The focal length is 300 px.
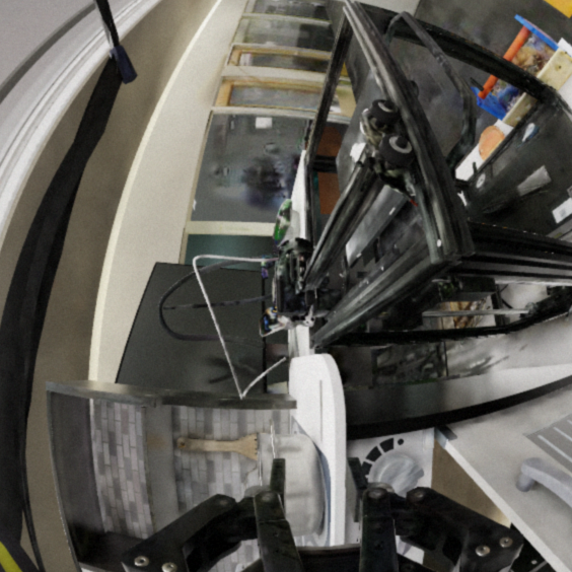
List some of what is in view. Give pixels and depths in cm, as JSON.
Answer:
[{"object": "wooden spatula", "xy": [192, 443], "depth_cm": 42.7}]

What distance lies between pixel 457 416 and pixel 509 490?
9.4cm

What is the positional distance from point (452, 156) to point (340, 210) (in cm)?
11.1

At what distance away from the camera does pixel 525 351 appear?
1.629 ft

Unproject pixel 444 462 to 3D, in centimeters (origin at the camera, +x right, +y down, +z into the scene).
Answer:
(27.4, 31.4, 40.5)

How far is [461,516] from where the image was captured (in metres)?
0.07

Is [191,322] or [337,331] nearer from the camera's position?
[337,331]

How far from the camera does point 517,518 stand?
0.11 metres

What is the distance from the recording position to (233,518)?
9.6 cm

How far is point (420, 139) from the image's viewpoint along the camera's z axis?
0.552 feet

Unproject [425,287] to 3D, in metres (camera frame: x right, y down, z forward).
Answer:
(0.161, 0.002, 0.317)

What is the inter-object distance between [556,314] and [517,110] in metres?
0.43

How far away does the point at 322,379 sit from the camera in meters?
0.25

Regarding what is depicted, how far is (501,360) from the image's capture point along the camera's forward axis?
1.878 ft

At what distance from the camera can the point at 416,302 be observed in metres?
0.34

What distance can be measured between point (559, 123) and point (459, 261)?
1.615 feet

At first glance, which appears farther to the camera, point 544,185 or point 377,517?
point 544,185
